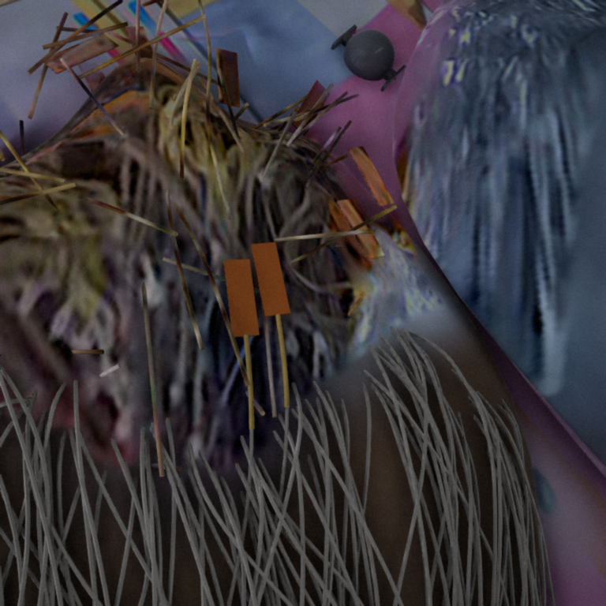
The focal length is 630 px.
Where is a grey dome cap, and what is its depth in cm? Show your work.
Position in the image: (379, 49)
Endpoints: (347, 30), (393, 80)
Size in the image = sqrt((393 - 347)^2 + (80 - 30)^2) = 68 px
True size: about 3.3 cm
Distance from the camera = focal length * true size / size in the image = 630 * 3.3 / 68 = 30.6 cm
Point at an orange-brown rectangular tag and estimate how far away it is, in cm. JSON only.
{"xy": [274, 278], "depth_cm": 20.5}
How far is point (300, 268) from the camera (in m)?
0.222
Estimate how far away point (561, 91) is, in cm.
22.8
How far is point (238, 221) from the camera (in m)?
0.214
